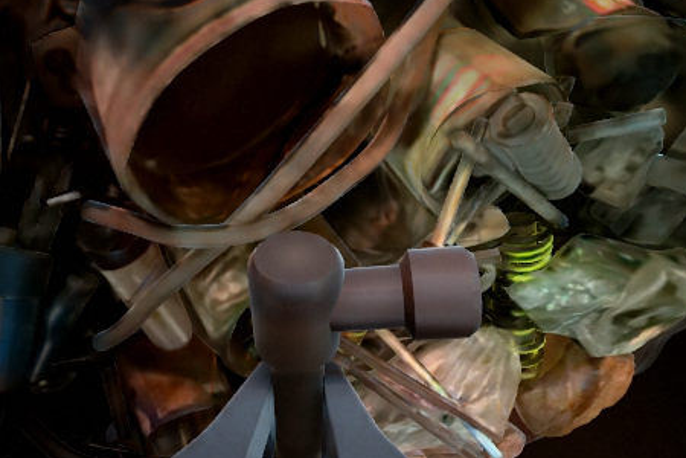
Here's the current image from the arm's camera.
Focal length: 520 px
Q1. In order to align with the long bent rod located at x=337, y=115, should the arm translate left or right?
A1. Should be right.

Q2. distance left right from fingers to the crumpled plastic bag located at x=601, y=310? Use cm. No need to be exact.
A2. 25 centimetres right to line up with the crumpled plastic bag located at x=601, y=310.

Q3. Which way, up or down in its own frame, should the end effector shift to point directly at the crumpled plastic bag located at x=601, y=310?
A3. In the tool frame, pointing straight at the crumpled plastic bag located at x=601, y=310 requires the gripper to move down.

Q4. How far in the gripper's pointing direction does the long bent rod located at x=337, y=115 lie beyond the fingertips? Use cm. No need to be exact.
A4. Around 26 centimetres forward.

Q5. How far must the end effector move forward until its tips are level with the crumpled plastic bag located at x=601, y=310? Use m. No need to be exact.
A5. Roughly 0.28 metres ahead of the tips.

